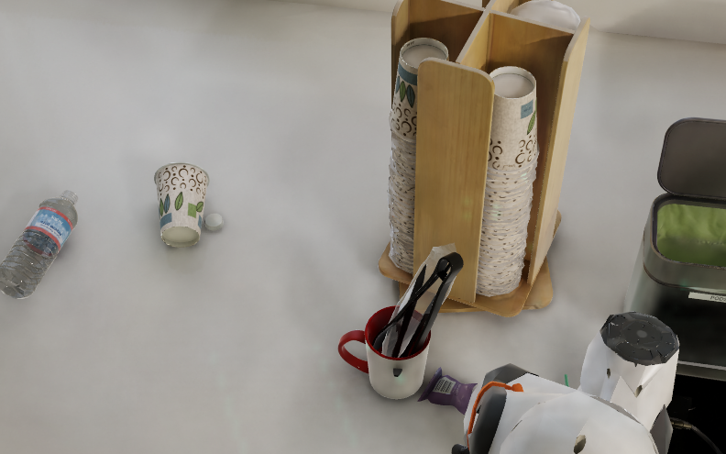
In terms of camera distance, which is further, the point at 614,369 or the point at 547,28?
the point at 547,28

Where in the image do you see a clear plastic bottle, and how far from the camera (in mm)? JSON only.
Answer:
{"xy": [28, 267], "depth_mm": 1644}

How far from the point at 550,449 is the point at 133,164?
4.194 ft

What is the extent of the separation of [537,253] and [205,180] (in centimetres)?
53.5

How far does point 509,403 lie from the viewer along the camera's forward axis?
872mm

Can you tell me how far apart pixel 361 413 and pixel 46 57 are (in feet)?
3.119

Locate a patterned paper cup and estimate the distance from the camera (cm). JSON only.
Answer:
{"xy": [180, 197], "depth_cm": 170.9}

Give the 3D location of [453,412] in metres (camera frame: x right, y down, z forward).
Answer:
(0.123, 0.253, 1.533)

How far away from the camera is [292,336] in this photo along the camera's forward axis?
162.1cm

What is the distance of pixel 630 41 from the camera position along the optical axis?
6.636ft

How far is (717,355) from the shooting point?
155.4 centimetres

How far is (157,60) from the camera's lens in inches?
79.63

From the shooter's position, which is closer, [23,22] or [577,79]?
[577,79]

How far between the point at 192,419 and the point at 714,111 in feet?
3.318

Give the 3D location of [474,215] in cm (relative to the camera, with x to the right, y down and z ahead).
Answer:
(14.6, -1.4, 147.4)

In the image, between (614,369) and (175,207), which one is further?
(175,207)

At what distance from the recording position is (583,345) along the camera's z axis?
160.1 cm

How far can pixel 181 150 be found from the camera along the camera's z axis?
6.139 feet

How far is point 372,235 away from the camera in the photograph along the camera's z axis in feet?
5.715
